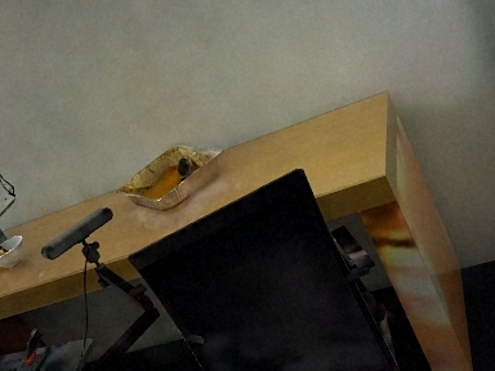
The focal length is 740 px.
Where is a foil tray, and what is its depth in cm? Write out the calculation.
Position in the image: (165, 191)
Endpoints: (137, 204), (211, 148)
Size in the image = sqrt((211 - 137)**2 + (204 - 148)**2) = 93 px
Actual size ~ 29.7 cm
Distance from the camera = focal length * actual size / size in the image = 740 * 29.7 / 93 = 236.3 cm
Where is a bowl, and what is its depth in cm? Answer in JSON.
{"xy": [7, 260], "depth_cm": 242.6}
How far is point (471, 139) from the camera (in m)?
2.280
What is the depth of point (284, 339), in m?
1.908
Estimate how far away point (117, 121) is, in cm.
255.2
